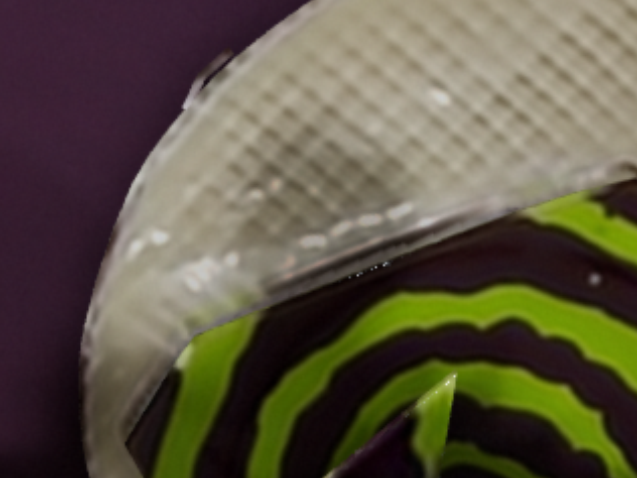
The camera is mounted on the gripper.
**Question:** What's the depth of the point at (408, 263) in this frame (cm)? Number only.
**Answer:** 13.5

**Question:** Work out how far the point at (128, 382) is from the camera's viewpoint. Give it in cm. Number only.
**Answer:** 14.1

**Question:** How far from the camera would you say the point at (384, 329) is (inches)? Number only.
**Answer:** 5.4

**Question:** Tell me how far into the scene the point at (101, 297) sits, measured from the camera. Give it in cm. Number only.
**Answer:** 13.9

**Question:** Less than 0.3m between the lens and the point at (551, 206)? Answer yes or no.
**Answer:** Yes.

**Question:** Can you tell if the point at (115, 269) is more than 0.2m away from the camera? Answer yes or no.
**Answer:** No.

